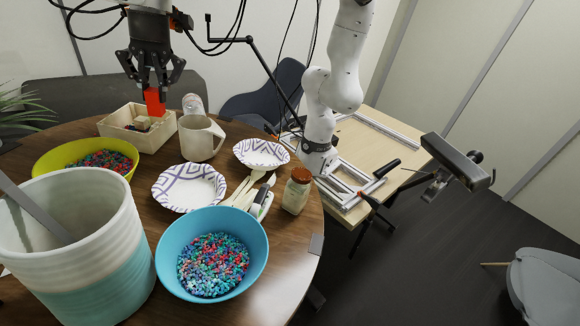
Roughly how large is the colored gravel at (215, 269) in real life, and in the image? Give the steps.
Real span ≈ 11.5 cm
Opposite edges: (193, 239), (231, 289)
Span in pixels = √((231 − 193)² + (289 − 239)²) = 63 px
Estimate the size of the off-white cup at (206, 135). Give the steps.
Real span ≈ 11.1 cm
Opposite edges: (179, 140), (225, 133)
Span in pixels = √((225 − 179)² + (140 − 133)²) = 47 px
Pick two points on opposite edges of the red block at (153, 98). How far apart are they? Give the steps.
Real span ≈ 6.6 cm
Opposite edges: (152, 87), (157, 117)
Span in pixels = √((157 − 152)² + (117 − 87)²) = 30 px
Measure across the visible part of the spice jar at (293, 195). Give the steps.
Real span ≈ 5.3 cm
Opposite edges: (283, 193), (306, 199)
Span in pixels = √((306 − 283)² + (199 − 193)²) = 24 px
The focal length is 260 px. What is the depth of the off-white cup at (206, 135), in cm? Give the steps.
Distance from the camera = focal length × real span / span in pixels = 260 × 11.1 / 47 = 61.4 cm
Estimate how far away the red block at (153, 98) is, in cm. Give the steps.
Distance from the camera = focal length × real span / span in pixels = 260 × 6.6 / 30 = 57.2 cm
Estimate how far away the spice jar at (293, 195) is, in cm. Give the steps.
Distance from the camera = focal length × real span / span in pixels = 260 × 5.3 / 24 = 57.4 cm
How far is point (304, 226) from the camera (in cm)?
56.1
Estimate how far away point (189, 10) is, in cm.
165.4
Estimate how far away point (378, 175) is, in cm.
106.0
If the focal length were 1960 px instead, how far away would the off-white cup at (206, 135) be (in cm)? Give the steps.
Distance from the camera = focal length × real span / span in pixels = 1960 × 11.1 / 47 = 462.9 cm
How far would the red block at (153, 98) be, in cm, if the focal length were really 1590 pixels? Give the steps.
Distance from the camera = focal length × real span / span in pixels = 1590 × 6.6 / 30 = 349.8 cm
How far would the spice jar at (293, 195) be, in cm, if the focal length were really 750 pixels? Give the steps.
Distance from the camera = focal length × real span / span in pixels = 750 × 5.3 / 24 = 165.6 cm
